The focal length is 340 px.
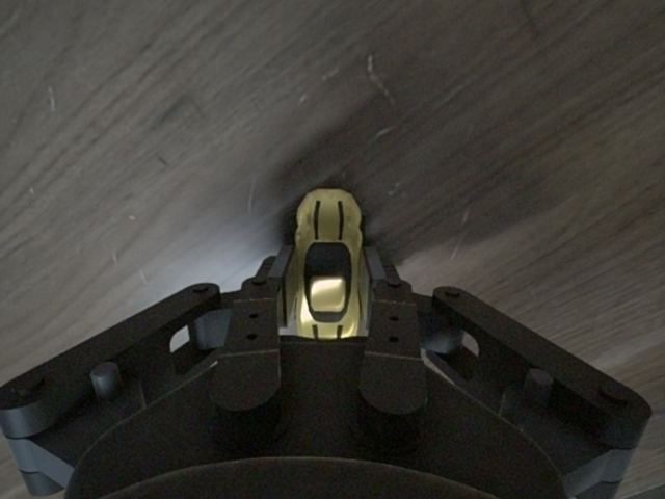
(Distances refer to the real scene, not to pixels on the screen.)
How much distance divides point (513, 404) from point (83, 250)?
18.5 centimetres

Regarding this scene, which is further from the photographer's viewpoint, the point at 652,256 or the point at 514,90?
the point at 652,256

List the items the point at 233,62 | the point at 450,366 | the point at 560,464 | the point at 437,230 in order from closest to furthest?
the point at 560,464, the point at 450,366, the point at 233,62, the point at 437,230

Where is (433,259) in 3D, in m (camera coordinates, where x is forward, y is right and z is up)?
(0.160, 0.048, -0.005)

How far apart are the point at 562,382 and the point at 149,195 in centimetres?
16.3

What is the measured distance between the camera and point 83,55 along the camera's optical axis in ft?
0.44

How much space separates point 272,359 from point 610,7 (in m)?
0.17

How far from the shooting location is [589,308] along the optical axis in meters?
0.17

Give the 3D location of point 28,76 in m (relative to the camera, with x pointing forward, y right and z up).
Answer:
(0.136, -0.123, 0.070)

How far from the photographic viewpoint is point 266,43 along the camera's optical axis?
0.429 ft

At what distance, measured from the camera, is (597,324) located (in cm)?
17.1

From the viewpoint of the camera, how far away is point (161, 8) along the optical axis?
0.13 meters

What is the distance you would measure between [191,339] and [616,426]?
0.366ft

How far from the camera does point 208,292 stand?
10.9 cm

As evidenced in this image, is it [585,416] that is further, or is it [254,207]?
[254,207]

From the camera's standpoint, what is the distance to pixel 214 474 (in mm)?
28

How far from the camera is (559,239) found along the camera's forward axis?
0.16m

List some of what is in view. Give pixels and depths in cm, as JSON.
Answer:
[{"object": "yellow toy car", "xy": [325, 284], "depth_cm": 14.3}]
